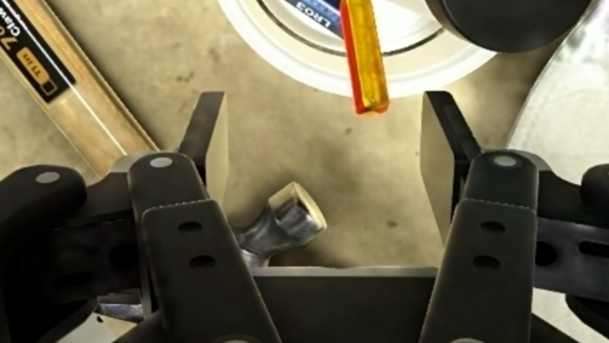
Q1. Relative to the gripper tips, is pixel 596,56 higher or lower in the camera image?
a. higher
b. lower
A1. a. higher

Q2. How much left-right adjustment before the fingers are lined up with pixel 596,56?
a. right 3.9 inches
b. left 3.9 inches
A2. a. right 3.9 inches

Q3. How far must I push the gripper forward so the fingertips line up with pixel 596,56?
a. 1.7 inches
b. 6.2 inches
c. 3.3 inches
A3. c. 3.3 inches

